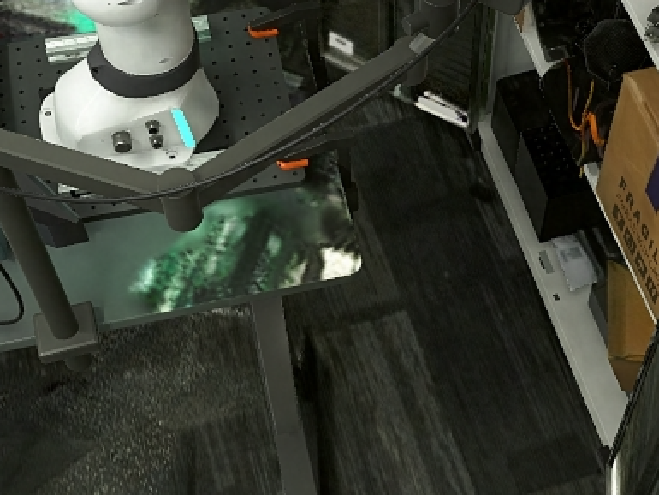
<question>distance camera pixel <9, 172>
Tell me briefly.</question>
<answer>In this image, the depth of pixel <9, 172> is roughly 1.26 m.</answer>
<question>Compute the norm of the vector from pixel <9, 172> to pixel <572, 252>. Tell me briefly.</question>
<answer>The segment joining pixel <9, 172> and pixel <572, 252> has a length of 1.59 m.</answer>
<question>please estimate depth for pixel <327, 350>
Tell me briefly.</question>
<answer>Relative to the camera, pixel <327, 350> sits at a depth of 2.75 m.</answer>
<question>Which is at a greater distance from the camera, pixel <346, 100> or pixel <488, 372>? Tell me briefly.</question>
<answer>Of the two, pixel <346, 100> and pixel <488, 372>, the farther is pixel <488, 372>.</answer>
